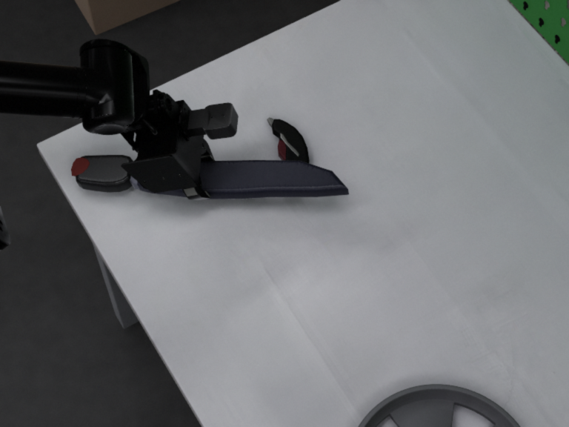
estimated depth of the gray spoked wheel at column 418, row 403 ... 5.3 ft
pixel column 330, row 18 depth estimate ... 6.7 ft
pixel column 470, row 48 depth from viewpoint ... 6.6 ft
proximity winner pixel column 50, row 253 vs pixel column 519, row 299 ... Pixel column 519, row 299
closer to camera (pixel column 71, row 46 vs pixel column 127, row 376) ... Pixel column 127, row 376
pixel column 30, row 128 depth value ... 9.1 ft
3D distance between the gray spoked wheel at column 418, row 403 and pixel column 50, row 253 ... 4.1 ft
distance from pixel column 519, row 299 to pixel column 470, row 48 ... 1.7 ft
